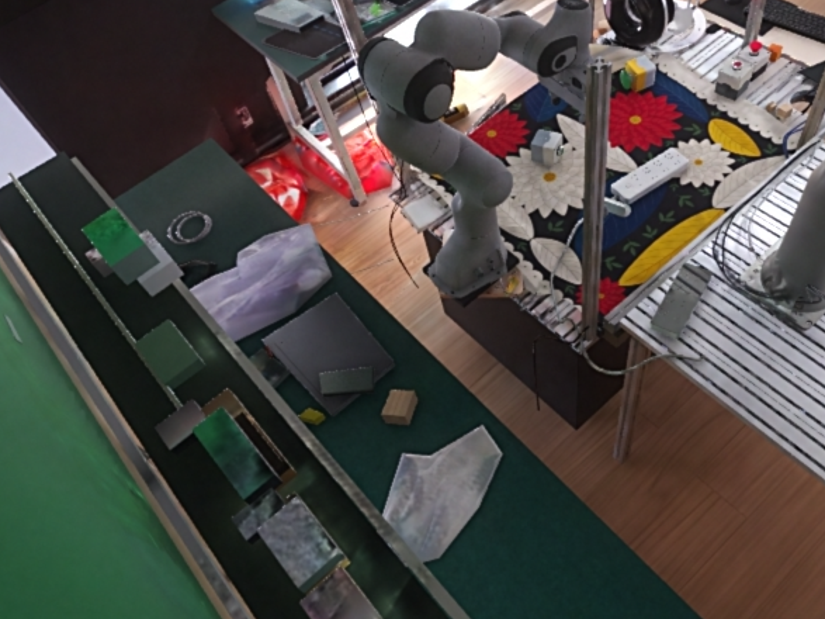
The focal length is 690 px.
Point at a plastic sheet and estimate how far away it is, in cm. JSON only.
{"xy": [415, 514], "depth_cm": 154.5}
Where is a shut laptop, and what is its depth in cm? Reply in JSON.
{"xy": [347, 342], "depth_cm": 181.0}
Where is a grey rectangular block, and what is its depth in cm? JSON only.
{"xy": [682, 301], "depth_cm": 164.8}
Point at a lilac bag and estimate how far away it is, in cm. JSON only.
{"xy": [274, 282], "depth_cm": 193.4}
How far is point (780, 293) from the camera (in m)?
1.605
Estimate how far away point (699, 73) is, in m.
2.180
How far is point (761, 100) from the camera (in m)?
2.092
